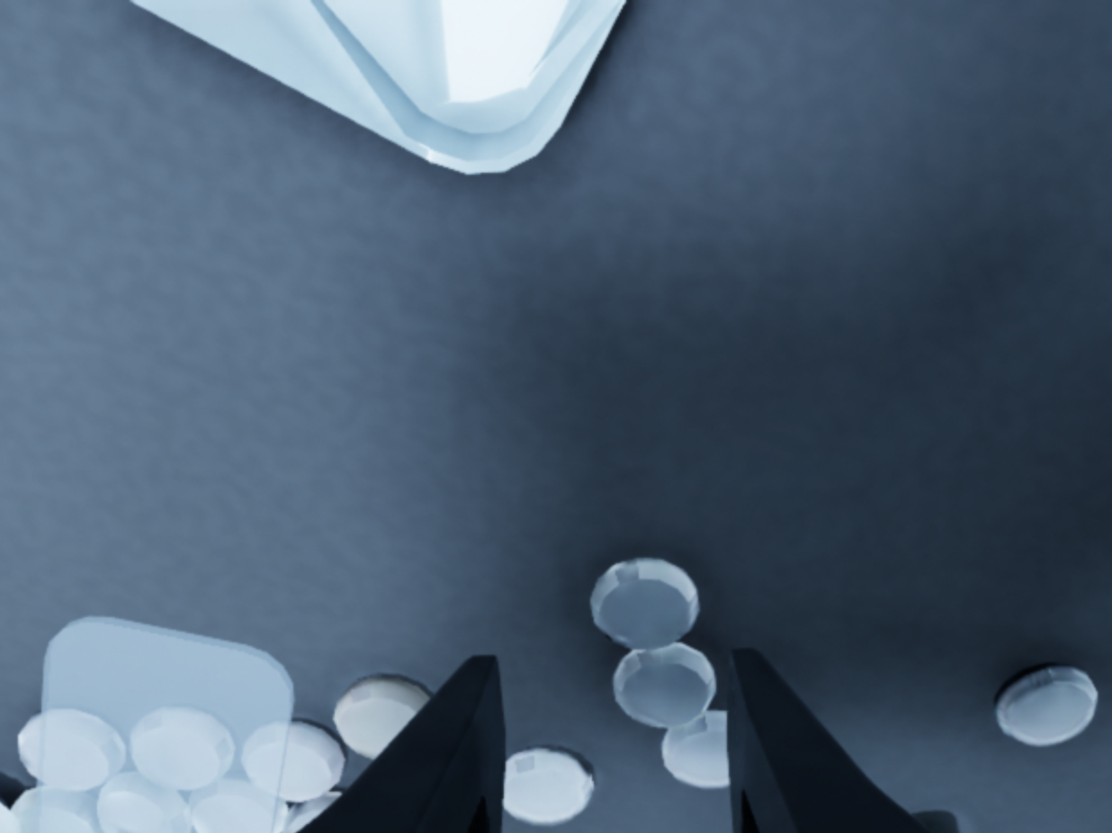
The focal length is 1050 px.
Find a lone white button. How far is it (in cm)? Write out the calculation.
Position in the image: (1046, 709)
Edge pixels: (993, 704), (1095, 704)
Span in the image = 1095 - 993 = 102 px
Actual span ≈ 1.3 cm
Depth = focal length * actual span / span in the image = 1050 * 1.3 / 102 = 13.4 cm
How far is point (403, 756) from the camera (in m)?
0.087
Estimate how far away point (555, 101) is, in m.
0.097
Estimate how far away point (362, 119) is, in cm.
9.7
